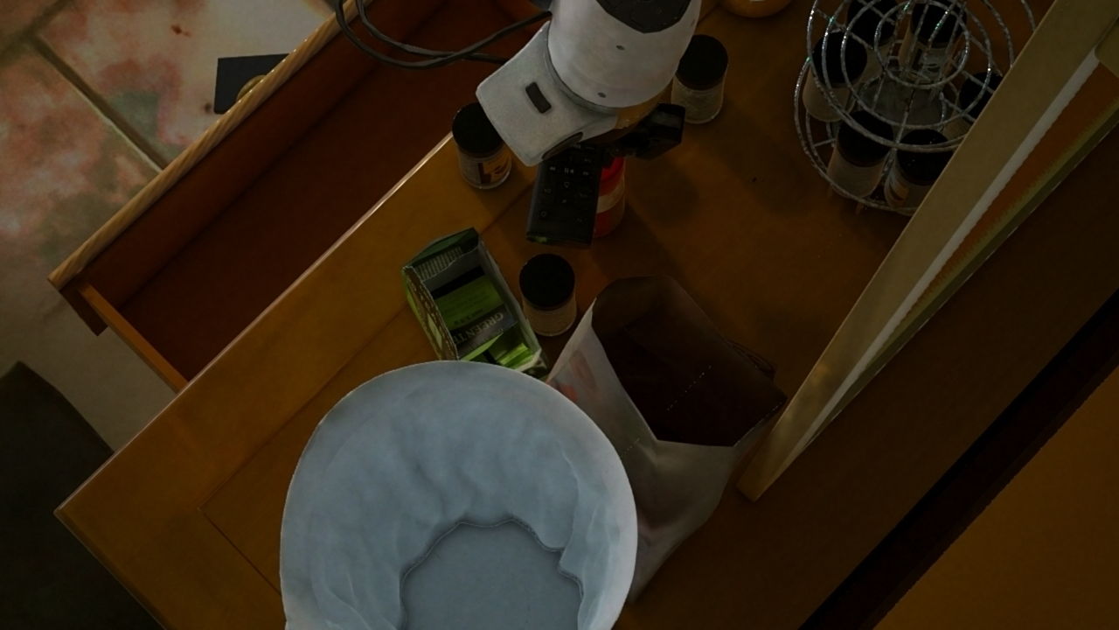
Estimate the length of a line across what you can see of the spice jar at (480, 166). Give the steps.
Actual size ≈ 4.5 cm
Edges: (459, 167), (511, 165)
Size in pixels = √((511 - 459)² + (167 - 165)²) = 52 px
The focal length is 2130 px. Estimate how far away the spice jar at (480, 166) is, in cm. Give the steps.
Distance from the camera = focal length × actual size / size in pixels = 2130 × 4.5 / 52 = 184.3 cm
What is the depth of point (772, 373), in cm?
152.0
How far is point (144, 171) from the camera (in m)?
2.767
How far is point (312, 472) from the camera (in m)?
1.418
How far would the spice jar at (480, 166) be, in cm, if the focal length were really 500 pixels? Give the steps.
Distance from the camera = focal length × actual size / size in pixels = 500 × 4.5 / 52 = 43.3 cm
